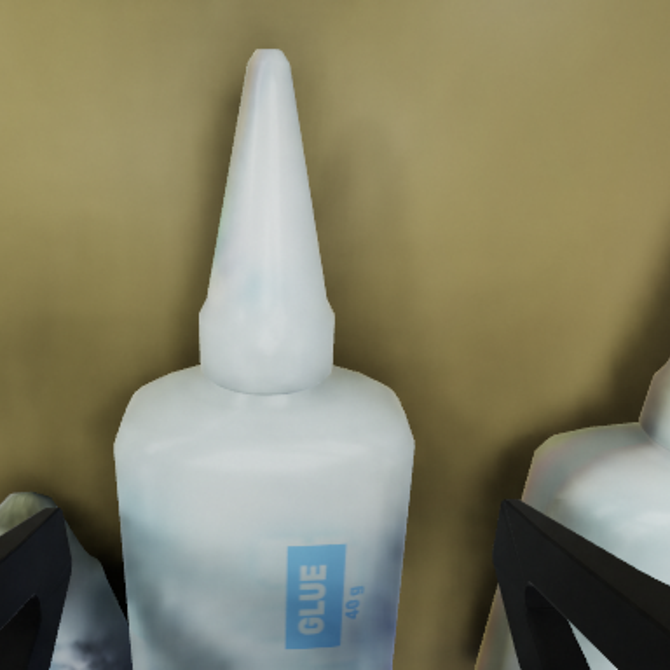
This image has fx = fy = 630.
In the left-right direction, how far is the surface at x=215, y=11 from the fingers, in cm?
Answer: Left: 1.1 centimeters.
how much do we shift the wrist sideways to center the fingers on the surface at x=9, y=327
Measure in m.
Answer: Left: 0.057 meters.
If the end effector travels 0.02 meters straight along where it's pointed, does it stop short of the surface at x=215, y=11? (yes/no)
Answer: Yes.
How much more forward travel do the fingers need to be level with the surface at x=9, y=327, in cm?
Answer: About 3.3 centimeters.
